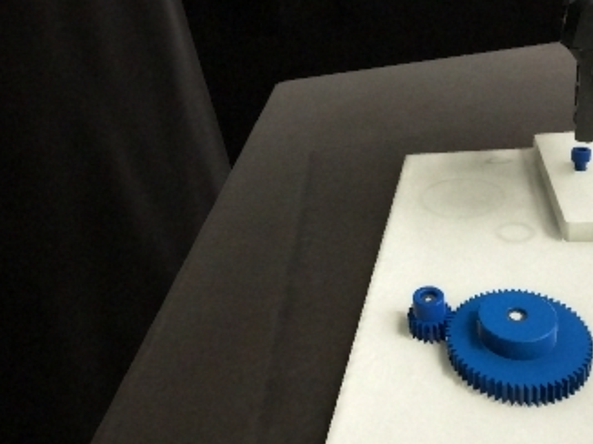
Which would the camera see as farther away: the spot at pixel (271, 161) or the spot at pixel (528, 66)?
the spot at pixel (528, 66)

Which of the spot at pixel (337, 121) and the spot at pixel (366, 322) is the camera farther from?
the spot at pixel (337, 121)

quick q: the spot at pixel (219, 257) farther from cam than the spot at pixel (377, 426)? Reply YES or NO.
YES

